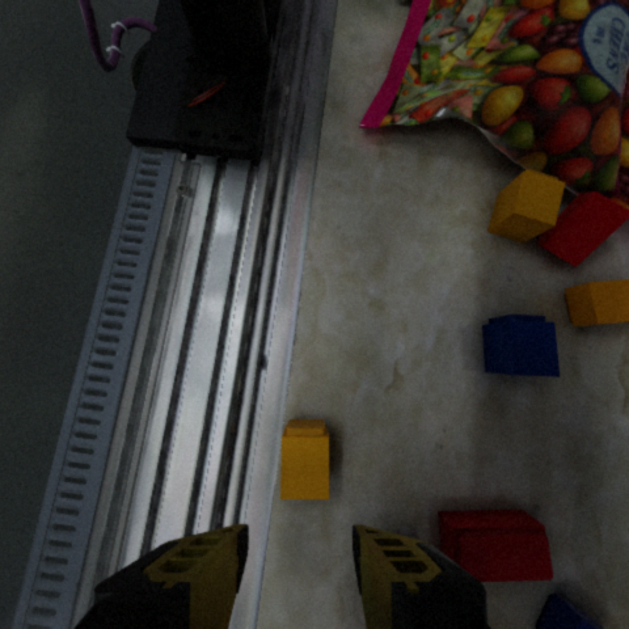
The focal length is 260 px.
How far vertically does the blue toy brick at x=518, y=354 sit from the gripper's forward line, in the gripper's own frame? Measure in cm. 8.5cm up
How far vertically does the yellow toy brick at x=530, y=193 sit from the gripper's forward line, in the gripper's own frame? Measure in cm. 20.7cm up
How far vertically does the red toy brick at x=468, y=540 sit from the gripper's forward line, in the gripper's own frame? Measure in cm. 3.6cm down
